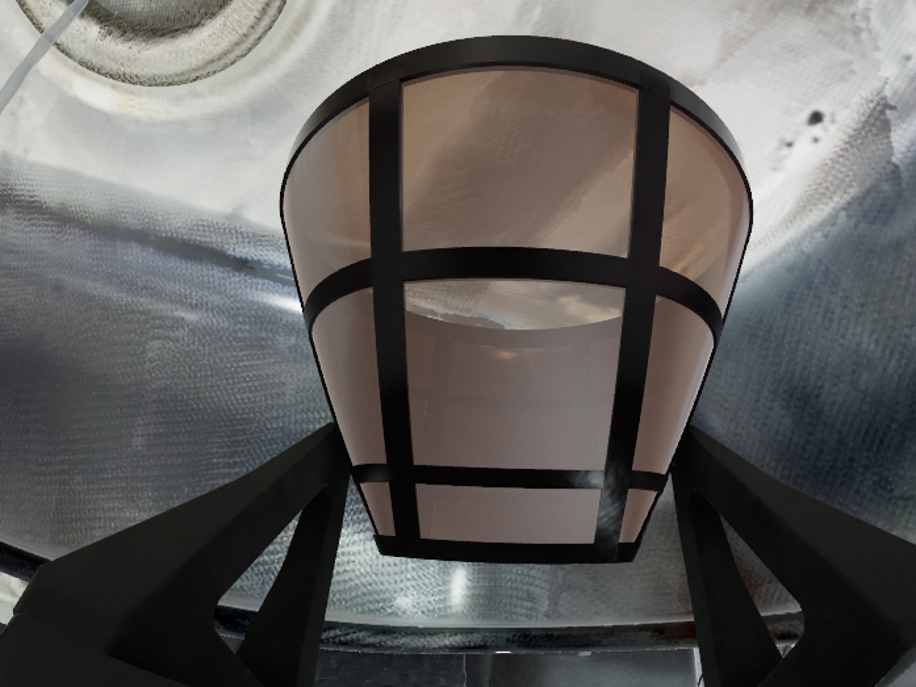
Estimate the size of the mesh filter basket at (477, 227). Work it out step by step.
True size ≈ 8.9 cm
Edges: (299, 300), (732, 300)
Size in the image = 732 - 299 = 433 px
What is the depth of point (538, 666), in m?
0.247
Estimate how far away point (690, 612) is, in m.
0.207
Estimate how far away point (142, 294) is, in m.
0.214
